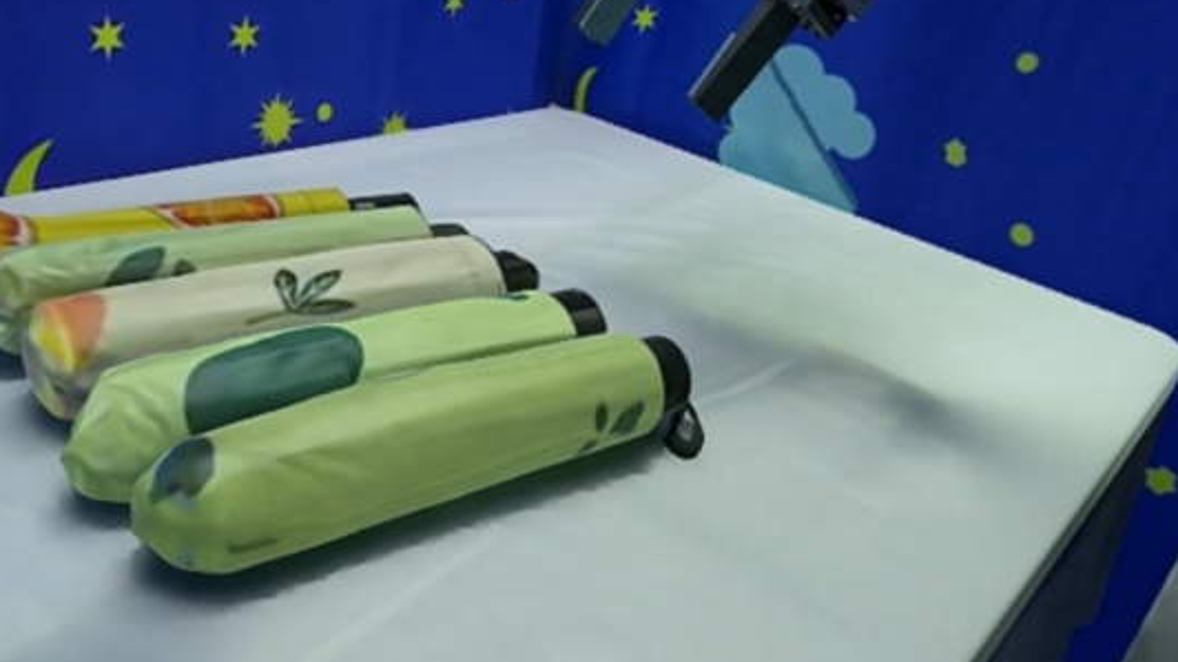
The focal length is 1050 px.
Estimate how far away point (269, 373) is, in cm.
43.2
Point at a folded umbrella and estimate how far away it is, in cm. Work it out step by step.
Position in the image: (680, 392)
Endpoints: (661, 336), (688, 460)
Size in pixels = sqrt((688 - 661)^2 + (460 - 336)^2) = 127 px
Actual size ≈ 6.2 cm
Distance from the camera = focal length * actual size / size in pixels = 1050 * 6.2 / 127 = 51.3 cm
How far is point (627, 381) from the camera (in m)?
0.47
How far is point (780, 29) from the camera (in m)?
0.53
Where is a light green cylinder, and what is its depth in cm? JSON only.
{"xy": [302, 454], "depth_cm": 38.4}
